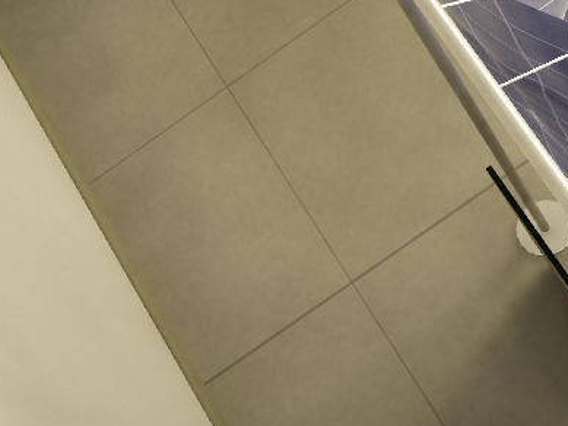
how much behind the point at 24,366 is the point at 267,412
3.0 ft
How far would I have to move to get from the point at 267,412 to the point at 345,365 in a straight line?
0.7 ft
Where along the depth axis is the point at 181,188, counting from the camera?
12.3 ft
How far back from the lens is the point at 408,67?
11.9 ft
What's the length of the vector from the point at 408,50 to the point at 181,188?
2.1 ft
